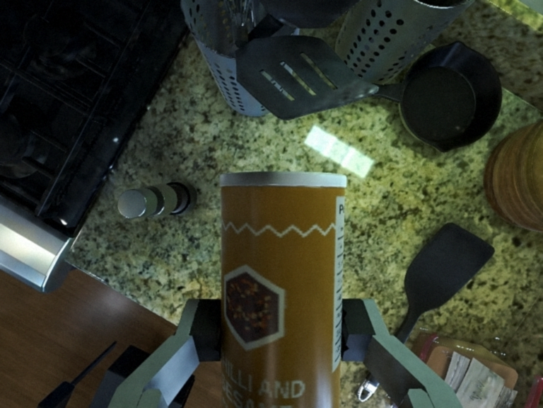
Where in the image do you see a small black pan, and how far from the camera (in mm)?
[428, 94], 412 mm

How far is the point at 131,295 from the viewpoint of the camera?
1.409 ft

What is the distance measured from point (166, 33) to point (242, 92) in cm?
20.4

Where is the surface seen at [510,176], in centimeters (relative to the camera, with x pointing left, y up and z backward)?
(-35.7, 4.2, -37.1)

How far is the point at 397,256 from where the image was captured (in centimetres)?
42.7

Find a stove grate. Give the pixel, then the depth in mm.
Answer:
[27, 53], 370 mm

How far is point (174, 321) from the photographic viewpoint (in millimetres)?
431

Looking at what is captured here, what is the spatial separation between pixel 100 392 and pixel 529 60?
1.644 m

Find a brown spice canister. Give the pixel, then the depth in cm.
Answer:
(272, 253), 7.7 cm

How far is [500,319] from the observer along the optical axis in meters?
0.431

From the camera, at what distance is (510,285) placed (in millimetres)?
429

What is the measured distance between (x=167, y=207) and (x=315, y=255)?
289mm

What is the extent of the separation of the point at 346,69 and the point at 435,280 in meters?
0.407

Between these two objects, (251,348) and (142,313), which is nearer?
(251,348)

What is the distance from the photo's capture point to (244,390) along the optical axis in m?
0.082

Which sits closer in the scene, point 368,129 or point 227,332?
point 227,332

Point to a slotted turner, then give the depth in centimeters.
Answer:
(350, 93), 16.4 centimeters

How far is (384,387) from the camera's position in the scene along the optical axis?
89mm

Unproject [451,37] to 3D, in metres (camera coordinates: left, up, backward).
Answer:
(-0.277, 0.257, -0.382)

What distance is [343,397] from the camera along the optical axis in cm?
43.6

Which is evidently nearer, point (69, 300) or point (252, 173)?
point (252, 173)
